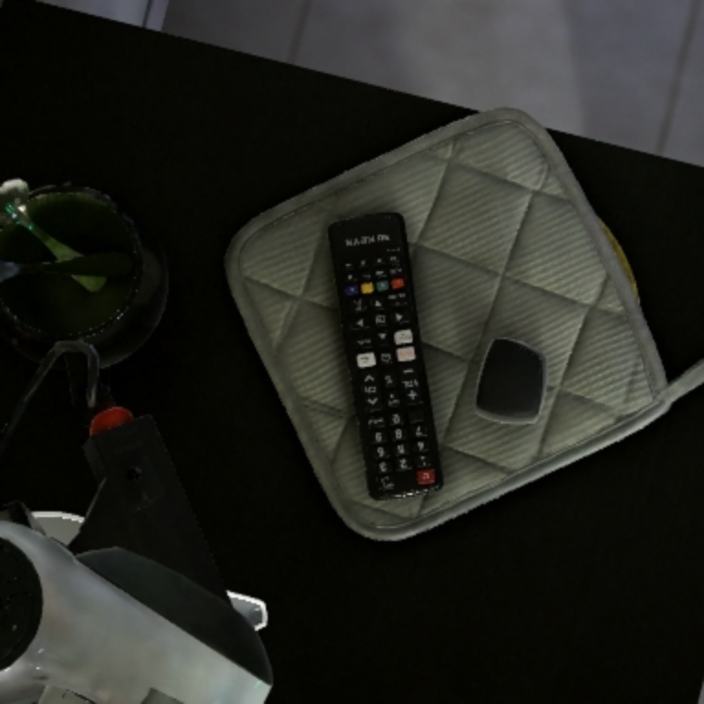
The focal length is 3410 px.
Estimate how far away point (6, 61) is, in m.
2.02
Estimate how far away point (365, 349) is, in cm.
196.7
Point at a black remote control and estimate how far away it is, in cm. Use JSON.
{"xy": [371, 360], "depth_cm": 196.4}
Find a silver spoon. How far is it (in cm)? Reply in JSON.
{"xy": [17, 215], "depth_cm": 190.1}
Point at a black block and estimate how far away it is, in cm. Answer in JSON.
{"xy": [517, 376], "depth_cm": 193.1}
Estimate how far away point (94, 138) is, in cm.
201.8
